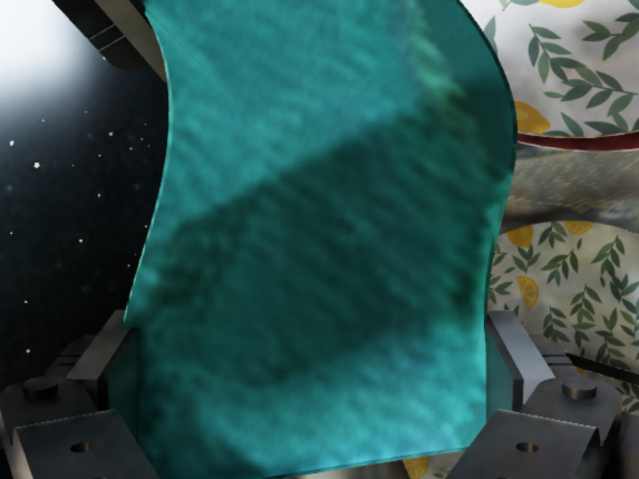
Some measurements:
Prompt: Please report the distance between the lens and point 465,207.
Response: It's about 16.5 centimeters away.

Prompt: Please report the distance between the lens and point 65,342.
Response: It's about 31.8 centimeters away.

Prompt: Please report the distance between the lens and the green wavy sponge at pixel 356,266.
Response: It's about 16.6 centimeters away.

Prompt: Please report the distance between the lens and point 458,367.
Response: It's about 16.4 centimeters away.

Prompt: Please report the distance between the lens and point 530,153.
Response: It's about 35.1 centimeters away.

